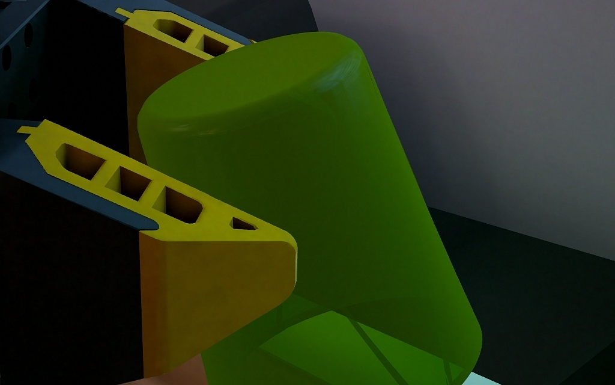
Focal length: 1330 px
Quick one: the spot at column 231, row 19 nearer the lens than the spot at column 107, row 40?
no

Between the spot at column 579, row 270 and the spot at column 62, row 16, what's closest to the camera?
the spot at column 62, row 16

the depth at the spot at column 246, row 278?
~286 mm

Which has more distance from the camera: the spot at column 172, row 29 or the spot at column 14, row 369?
the spot at column 172, row 29

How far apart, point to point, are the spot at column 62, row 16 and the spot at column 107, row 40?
~13 mm

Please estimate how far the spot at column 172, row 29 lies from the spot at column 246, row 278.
~102 mm

